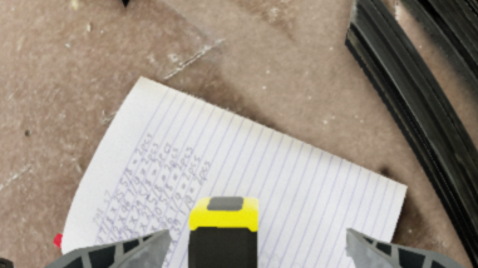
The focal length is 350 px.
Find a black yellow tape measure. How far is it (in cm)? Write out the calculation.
Location: (225, 254)
Endpoints: (188, 249), (258, 249)
Size in pixels = 258 − 188 = 70 px
True size ≈ 3.6 cm
Distance = focal length × true size / size in pixels = 350 × 3.6 / 70 = 18.0 cm
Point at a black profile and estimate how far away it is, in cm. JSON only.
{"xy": [453, 179], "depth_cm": 22.7}
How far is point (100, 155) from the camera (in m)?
0.218
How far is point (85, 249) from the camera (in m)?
0.080
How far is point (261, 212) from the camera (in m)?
0.220
